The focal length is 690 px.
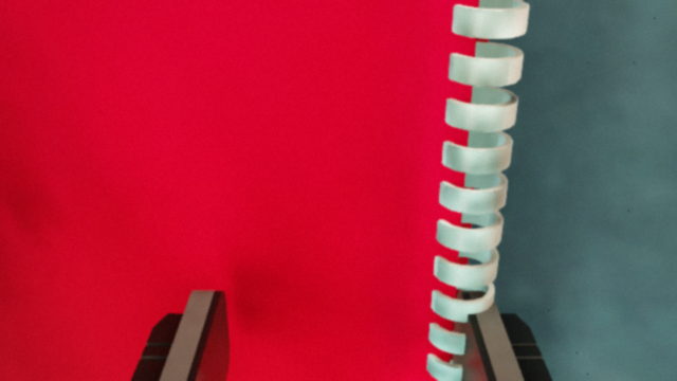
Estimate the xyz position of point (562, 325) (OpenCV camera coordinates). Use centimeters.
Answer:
(6.9, 4.2, 21.2)

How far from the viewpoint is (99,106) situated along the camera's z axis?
0.156 metres

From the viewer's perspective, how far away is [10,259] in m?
0.187

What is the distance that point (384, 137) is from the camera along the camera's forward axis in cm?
13.6

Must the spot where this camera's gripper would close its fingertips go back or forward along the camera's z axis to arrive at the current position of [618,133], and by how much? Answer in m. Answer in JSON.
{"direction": "forward", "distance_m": 0.027}

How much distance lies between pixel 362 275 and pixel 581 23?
0.086m

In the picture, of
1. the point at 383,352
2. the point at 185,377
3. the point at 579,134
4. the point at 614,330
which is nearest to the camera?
the point at 185,377

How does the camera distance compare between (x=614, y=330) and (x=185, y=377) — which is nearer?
(x=185, y=377)

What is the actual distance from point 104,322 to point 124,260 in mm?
23

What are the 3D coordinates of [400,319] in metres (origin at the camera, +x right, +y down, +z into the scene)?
(0.014, 0.028, 0.153)

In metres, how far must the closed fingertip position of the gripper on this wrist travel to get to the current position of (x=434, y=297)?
0.024

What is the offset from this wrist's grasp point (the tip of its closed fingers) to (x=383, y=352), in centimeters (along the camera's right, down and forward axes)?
(1.0, 0.5, 0.2)

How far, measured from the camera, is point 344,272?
15.3 cm

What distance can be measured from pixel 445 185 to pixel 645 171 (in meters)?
0.080

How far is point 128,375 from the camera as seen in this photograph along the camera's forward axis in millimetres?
191

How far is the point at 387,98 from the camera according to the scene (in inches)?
5.21

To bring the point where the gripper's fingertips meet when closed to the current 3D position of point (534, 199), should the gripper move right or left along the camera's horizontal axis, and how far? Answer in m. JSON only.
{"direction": "right", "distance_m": 0.056}

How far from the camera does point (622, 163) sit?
0.186m

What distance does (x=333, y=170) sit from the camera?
143 millimetres

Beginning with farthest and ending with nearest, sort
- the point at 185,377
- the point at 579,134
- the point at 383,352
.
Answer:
1. the point at 579,134
2. the point at 383,352
3. the point at 185,377

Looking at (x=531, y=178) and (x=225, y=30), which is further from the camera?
(x=531, y=178)

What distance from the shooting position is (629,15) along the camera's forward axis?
0.170 metres

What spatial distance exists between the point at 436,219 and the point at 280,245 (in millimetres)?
37

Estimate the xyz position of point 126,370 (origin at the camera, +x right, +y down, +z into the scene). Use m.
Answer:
(-0.059, 0.050, 0.191)

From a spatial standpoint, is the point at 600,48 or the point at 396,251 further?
the point at 600,48

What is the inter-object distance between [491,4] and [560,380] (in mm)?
140

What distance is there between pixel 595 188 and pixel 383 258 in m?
0.077
